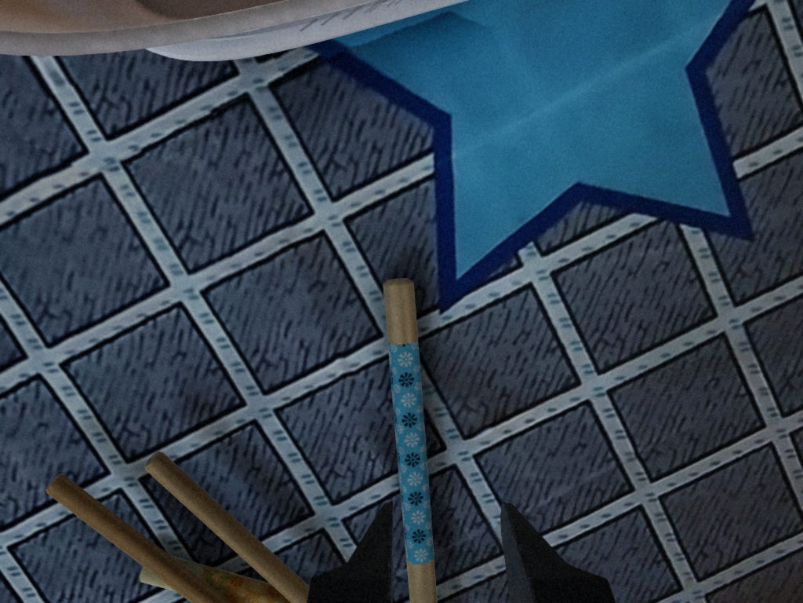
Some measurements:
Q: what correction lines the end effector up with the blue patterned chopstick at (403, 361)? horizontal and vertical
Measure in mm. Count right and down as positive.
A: [-8, -3]
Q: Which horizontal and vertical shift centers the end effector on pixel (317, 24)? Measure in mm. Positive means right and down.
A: [-28, -90]
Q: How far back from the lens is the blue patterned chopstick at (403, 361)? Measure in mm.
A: 233
